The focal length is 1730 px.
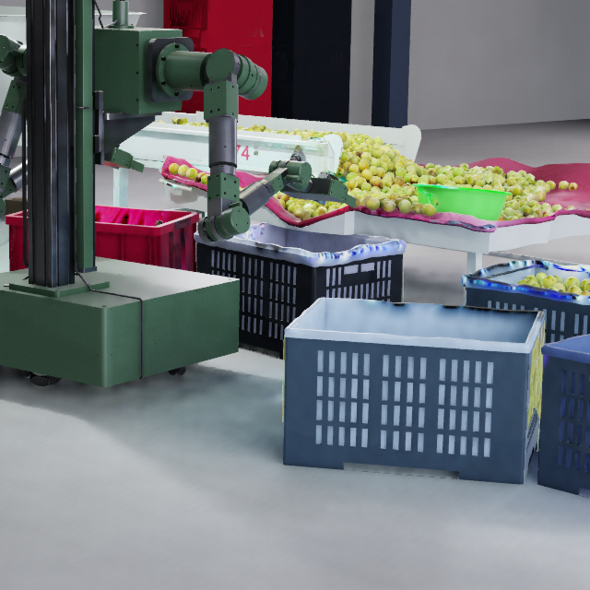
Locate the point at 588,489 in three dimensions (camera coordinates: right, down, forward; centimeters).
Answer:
(58.7, 38.8, 346.9)

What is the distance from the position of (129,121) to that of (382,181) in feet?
4.730

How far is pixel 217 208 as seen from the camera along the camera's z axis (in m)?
3.952

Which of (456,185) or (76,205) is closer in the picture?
(76,205)

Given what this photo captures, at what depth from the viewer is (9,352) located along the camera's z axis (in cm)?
423.7

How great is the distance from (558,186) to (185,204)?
123.3 cm

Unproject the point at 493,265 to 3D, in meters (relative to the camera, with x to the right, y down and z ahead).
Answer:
(0.494, -0.072, 4.310)

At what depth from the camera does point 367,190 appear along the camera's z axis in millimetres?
5469

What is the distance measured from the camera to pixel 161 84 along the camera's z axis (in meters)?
4.194

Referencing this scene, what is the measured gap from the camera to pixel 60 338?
412.5 centimetres

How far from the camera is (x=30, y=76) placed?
412.6 cm

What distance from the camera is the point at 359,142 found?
19.316 ft

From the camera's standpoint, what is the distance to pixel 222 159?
397.9 centimetres

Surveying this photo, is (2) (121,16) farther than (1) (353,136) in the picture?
No

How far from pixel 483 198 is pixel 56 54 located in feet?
4.099

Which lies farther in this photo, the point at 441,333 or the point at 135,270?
the point at 135,270

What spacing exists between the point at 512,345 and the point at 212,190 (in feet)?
2.813
